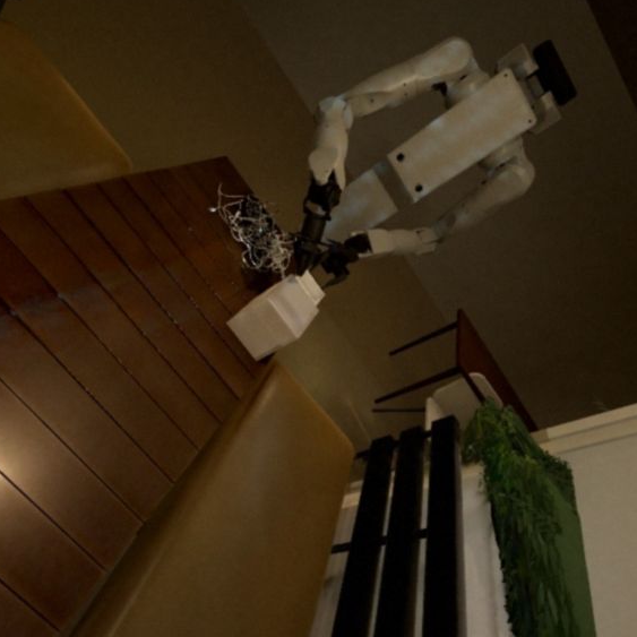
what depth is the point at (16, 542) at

0.55 metres

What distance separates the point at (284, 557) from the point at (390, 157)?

1.35 metres

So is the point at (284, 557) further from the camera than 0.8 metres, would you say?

Yep

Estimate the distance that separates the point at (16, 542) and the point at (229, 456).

0.75 metres

